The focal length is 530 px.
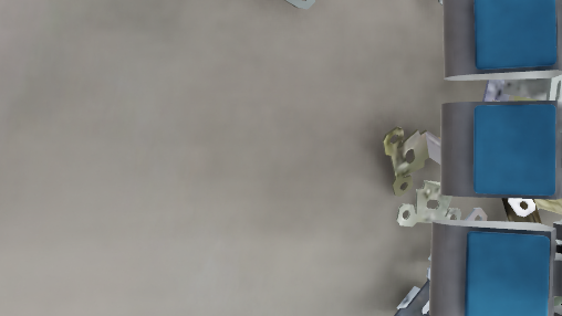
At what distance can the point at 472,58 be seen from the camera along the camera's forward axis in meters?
0.137

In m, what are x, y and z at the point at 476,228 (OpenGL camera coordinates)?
(0.048, -0.017, -0.132)

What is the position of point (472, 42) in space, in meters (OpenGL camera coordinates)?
(0.049, 0.030, -0.137)

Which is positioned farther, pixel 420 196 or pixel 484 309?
pixel 420 196

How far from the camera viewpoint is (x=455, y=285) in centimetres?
13.3

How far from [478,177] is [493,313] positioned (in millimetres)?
33

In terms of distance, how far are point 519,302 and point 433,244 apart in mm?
23

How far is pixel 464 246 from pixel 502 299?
0.58 inches

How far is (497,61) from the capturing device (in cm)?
13.3

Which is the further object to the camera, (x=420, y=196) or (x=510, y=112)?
(x=420, y=196)

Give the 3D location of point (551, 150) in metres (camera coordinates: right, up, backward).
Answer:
(0.065, 0.002, -0.129)

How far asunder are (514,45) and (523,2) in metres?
0.011

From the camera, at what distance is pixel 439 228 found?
0.446 feet

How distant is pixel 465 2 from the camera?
0.449 feet

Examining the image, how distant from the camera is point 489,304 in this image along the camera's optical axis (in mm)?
129

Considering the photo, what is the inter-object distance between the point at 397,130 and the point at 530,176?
0.224 ft

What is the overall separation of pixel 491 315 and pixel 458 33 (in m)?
0.071

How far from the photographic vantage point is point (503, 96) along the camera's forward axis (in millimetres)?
201

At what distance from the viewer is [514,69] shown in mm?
134

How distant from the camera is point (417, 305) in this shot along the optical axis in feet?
0.664
